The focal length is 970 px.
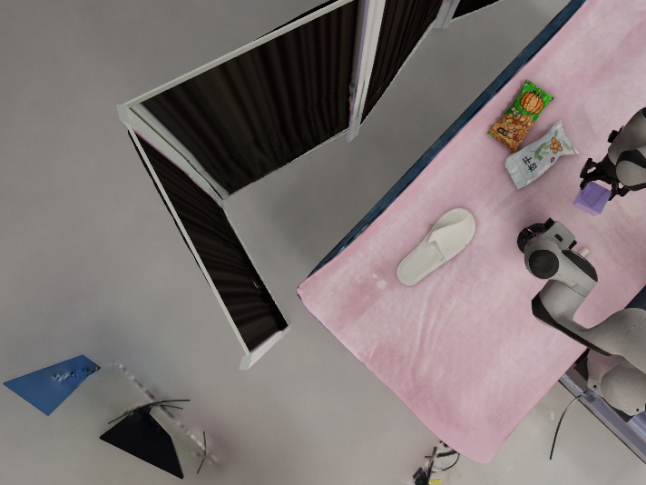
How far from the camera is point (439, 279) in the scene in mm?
2764

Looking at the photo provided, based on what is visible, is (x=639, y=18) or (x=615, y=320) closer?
(x=615, y=320)

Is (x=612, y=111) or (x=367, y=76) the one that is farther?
(x=612, y=111)

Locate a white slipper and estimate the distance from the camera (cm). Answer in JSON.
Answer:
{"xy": [452, 237], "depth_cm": 274.2}

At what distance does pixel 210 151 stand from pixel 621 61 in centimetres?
121.5

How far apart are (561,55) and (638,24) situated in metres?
0.242

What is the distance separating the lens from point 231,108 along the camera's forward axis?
2222 millimetres

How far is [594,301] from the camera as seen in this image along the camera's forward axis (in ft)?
9.048

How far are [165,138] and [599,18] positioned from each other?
1378 mm

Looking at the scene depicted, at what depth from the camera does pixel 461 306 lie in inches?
108.66

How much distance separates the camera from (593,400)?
10.191ft

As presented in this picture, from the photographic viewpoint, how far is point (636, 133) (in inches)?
93.80

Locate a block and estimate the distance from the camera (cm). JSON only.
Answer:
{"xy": [598, 195], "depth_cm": 260.9}

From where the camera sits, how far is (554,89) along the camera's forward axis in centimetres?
278.8

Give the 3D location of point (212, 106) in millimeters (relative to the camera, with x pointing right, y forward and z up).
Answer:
(-241, 2105, 297)

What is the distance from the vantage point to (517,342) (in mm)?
2754

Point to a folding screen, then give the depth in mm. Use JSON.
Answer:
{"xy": [222, 143], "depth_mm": 2521}

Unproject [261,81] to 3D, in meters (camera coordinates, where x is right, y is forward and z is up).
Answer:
(-0.135, 2.120, 0.355)

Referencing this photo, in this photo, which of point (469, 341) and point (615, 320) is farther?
point (469, 341)

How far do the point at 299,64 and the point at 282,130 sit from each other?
593 millimetres
